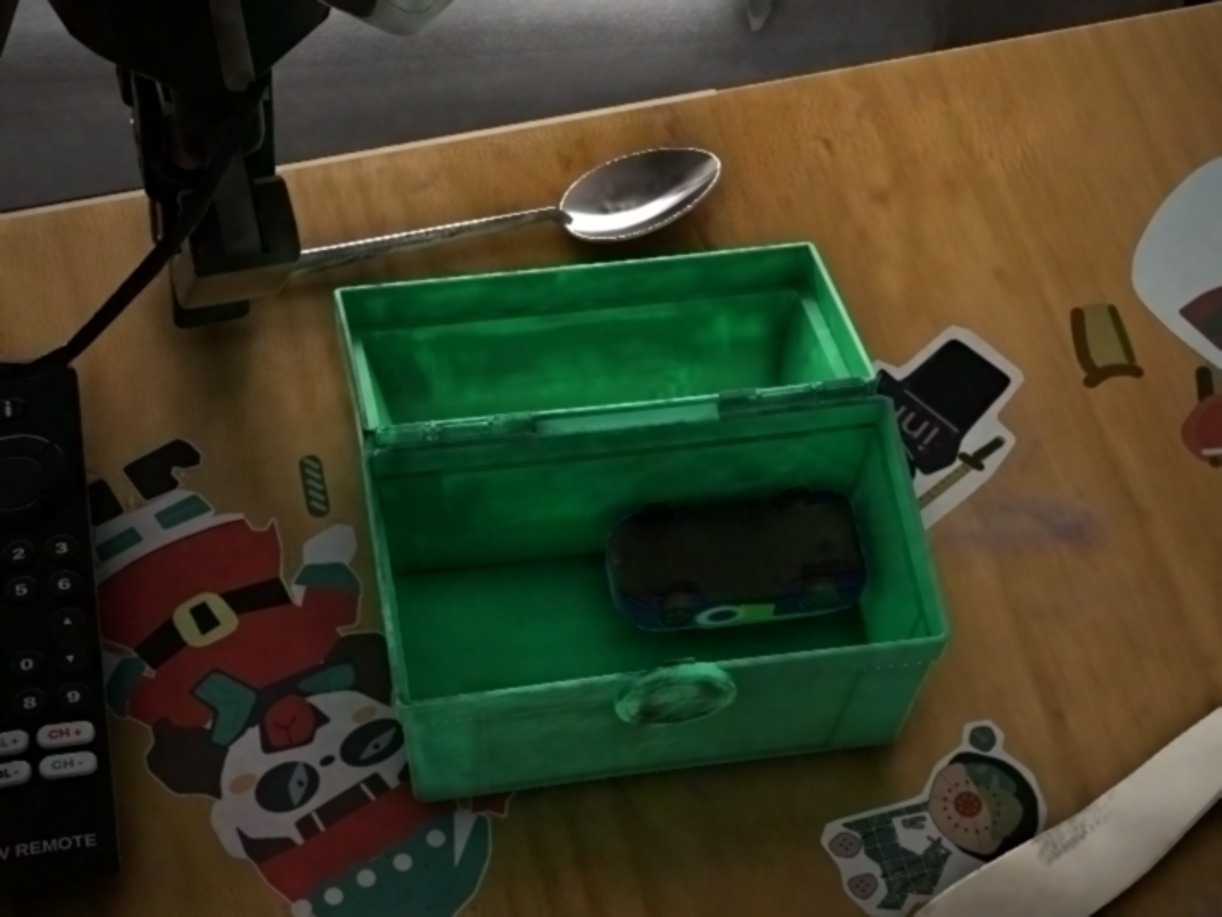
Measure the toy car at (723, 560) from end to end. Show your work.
Physical span ~ 6.9 cm
Opposite edges: (607, 574), (862, 545)
Span in pixels = sqrt((862 - 607)**2 + (574 - 545)**2) = 257 px
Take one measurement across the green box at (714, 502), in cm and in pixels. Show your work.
Physical span ~ 14.4 cm
Opposite edges: (372, 546), (911, 477)
Span in pixels = sqrt((911 - 372)**2 + (546 - 477)**2) = 543 px
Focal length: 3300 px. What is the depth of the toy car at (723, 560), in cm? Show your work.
Distance from the camera = focal length * physical span / span in pixels = 3300 * 6.9 / 257 = 88.6 cm
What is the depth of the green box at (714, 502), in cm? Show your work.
Distance from the camera = focal length * physical span / span in pixels = 3300 * 14.4 / 543 = 87.5 cm
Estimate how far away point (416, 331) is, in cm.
91.2
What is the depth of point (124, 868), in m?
0.839
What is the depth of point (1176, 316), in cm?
95.4
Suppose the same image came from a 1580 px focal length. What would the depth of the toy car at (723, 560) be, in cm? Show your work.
Distance from the camera = focal length * physical span / span in pixels = 1580 * 6.9 / 257 = 42.4 cm
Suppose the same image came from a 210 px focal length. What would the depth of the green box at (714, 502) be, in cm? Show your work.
Distance from the camera = focal length * physical span / span in pixels = 210 * 14.4 / 543 = 5.6 cm
